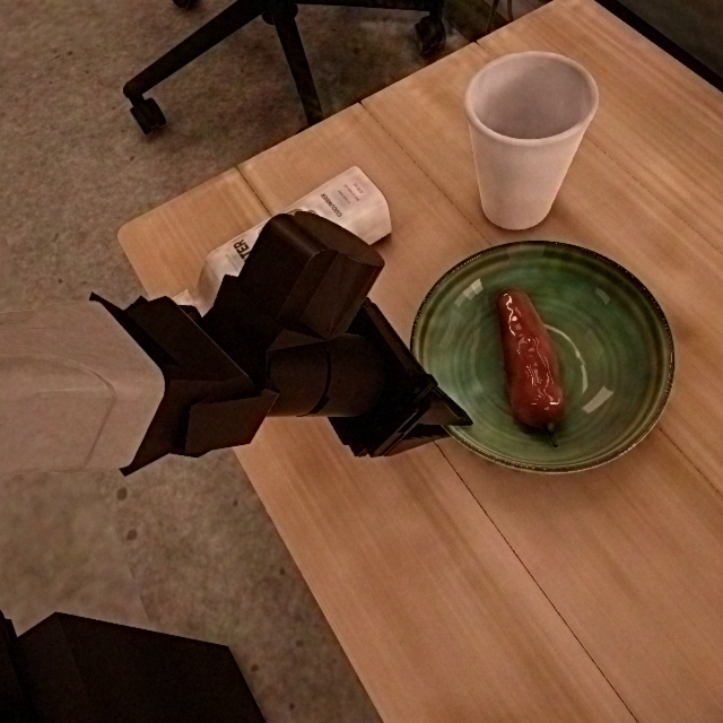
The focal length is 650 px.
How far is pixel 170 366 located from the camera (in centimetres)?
28.6

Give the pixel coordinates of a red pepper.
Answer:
(531, 394)

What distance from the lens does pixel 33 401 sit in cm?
23.9

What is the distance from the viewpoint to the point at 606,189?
0.624 metres

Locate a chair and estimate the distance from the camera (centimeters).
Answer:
[190,51], 131.8 centimeters

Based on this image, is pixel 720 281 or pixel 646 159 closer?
pixel 720 281

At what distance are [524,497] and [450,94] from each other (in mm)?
448

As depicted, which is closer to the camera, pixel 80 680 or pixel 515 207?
pixel 80 680

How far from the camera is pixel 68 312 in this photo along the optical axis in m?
0.279

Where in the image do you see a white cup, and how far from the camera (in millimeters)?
(532, 112), 577 millimeters

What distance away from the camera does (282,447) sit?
0.546 m

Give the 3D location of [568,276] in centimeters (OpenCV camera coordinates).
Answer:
(17.5, -7.2, 54.9)

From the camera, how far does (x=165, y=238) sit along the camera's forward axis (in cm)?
66.6

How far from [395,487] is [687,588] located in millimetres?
220

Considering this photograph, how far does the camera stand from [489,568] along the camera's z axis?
1.581 ft

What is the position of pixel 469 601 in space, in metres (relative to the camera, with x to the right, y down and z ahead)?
(0.079, 0.175, 0.473)

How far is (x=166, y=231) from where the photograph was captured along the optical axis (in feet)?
2.199

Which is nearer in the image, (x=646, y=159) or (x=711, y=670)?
(x=711, y=670)

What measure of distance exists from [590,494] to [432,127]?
41.2cm

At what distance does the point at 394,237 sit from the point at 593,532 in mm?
320
